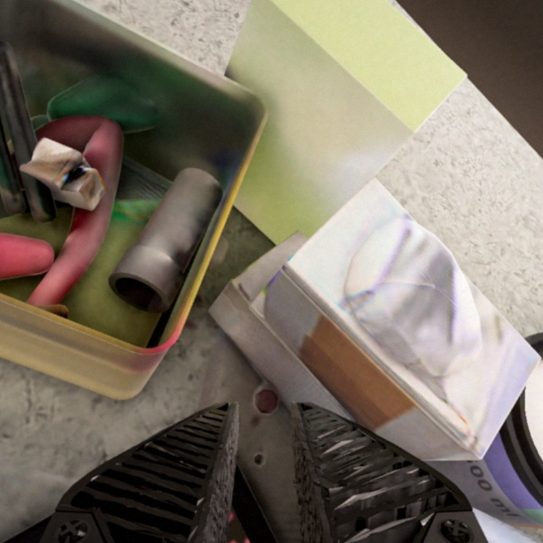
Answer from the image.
The distance from the small off-white scrap @ (82, 181) to the grey pipe fitting @ (150, 285) is 0.050 m.
Given the point at (525, 169) and the grey pipe fitting @ (150, 285), the farther one from the lens is the point at (525, 169).
Between the white box @ (386, 346) and the point at (198, 121), the one lying at greater depth is the point at (198, 121).
When the point at (24, 277) and the point at (368, 323) are compared by distance to the camera, the closer is the point at (368, 323).
Straight-line distance, the point at (264, 32) to the white box @ (386, 346): 0.144 m.
